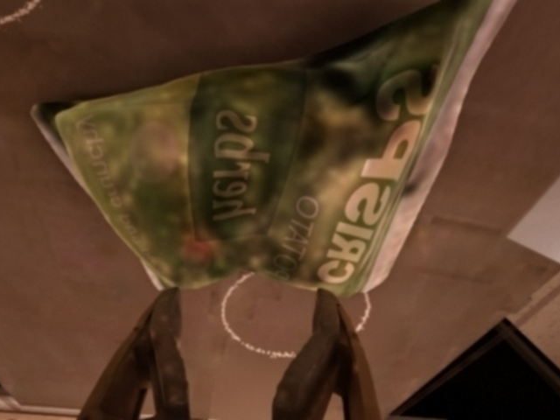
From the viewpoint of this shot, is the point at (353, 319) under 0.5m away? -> Yes.
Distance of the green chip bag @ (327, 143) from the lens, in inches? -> About 2.8in.
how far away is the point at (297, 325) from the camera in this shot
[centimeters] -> About 24.5cm.
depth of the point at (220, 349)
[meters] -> About 0.261m.
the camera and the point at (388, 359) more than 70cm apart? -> No.
